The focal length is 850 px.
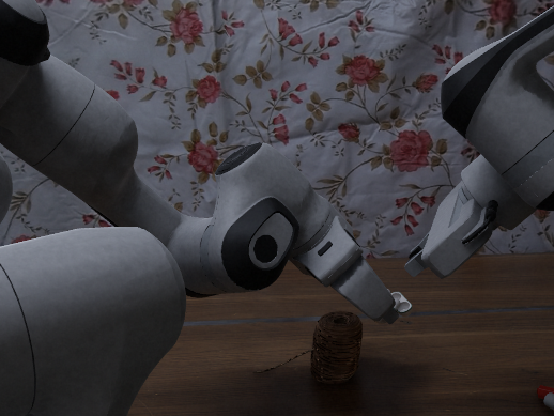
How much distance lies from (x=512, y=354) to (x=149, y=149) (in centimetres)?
76.0

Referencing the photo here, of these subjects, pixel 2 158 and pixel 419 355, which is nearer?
pixel 2 158

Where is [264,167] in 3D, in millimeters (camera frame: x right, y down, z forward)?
(-14, -48, 1015)

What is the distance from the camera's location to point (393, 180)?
1635mm

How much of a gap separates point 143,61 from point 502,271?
762 millimetres

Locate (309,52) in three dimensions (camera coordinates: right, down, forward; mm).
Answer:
(61, -288, 1576)

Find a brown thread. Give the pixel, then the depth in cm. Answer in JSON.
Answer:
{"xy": [334, 358], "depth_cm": 117.5}

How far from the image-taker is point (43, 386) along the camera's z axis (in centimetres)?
53.8

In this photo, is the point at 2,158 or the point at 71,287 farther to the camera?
the point at 2,158

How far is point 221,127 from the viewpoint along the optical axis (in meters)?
1.591

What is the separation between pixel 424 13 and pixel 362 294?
709 millimetres

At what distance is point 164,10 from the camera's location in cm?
154.0

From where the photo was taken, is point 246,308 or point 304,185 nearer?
point 304,185

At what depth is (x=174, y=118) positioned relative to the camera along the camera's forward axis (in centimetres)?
159.0

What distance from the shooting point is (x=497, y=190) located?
3.021 ft

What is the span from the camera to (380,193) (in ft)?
5.381

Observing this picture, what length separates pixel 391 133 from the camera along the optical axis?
1618mm

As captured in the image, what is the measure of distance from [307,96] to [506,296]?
51.3 centimetres
